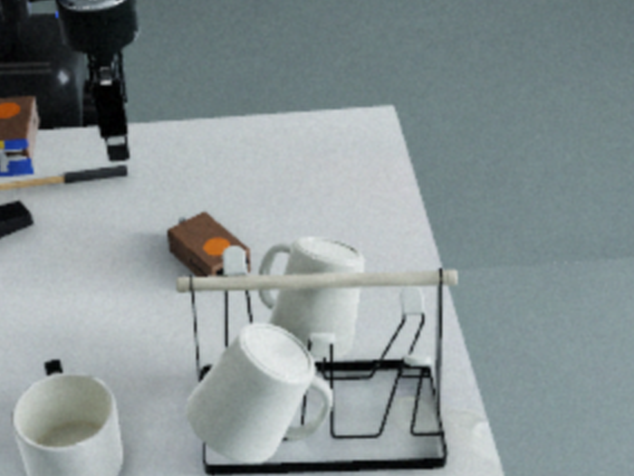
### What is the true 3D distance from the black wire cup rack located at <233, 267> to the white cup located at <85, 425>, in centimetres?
21 centimetres

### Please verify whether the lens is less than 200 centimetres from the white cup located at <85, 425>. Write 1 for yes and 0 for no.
1

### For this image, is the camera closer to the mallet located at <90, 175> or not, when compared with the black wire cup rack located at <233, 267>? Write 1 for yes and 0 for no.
0

